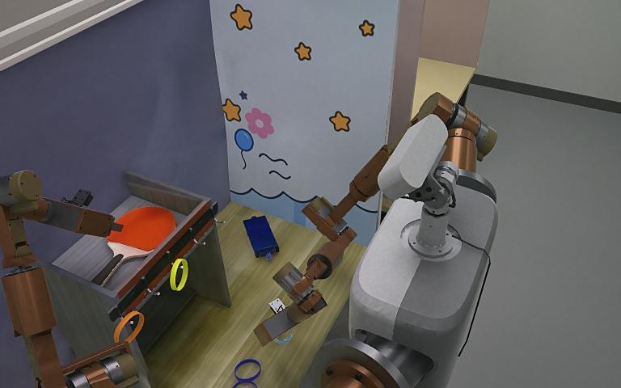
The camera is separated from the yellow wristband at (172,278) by 111.8 cm.
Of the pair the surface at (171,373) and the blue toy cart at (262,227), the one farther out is the blue toy cart at (262,227).
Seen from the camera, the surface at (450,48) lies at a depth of 253.0 cm.
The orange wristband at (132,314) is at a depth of 103.0 cm.
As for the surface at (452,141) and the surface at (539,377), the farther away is the surface at (539,377).
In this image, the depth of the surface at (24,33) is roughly 99.8 cm.
